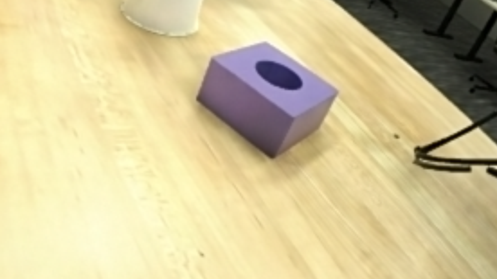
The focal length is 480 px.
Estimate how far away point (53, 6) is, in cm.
37.3
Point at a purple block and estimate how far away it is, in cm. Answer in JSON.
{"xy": [281, 96], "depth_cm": 32.3}
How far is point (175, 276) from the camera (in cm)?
22.2
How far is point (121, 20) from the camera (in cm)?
40.0
